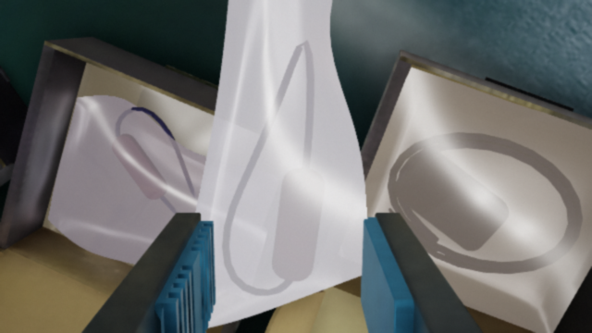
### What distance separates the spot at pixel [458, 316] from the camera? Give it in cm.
8.6

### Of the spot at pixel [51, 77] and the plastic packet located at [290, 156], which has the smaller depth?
plastic packet located at [290, 156]

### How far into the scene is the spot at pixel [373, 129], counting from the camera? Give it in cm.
20.4

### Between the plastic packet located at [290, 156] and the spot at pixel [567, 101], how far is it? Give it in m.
0.143

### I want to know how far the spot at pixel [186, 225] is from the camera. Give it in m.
0.129

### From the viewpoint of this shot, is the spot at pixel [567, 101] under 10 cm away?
Nope

